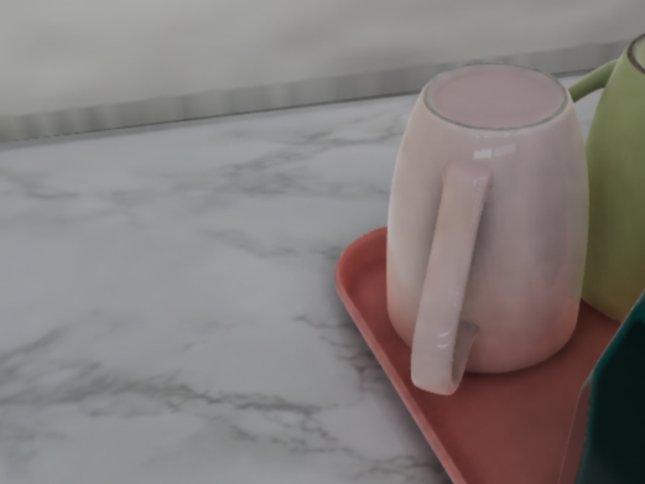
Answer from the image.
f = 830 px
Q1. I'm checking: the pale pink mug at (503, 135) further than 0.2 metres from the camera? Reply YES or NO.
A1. YES.

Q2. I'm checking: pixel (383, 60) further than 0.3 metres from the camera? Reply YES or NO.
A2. YES.

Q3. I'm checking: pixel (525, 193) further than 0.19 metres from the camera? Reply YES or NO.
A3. YES.

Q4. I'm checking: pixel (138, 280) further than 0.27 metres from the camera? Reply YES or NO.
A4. YES.

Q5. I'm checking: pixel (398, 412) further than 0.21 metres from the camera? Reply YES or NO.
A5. YES.

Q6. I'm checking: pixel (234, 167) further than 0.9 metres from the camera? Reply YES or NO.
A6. NO.

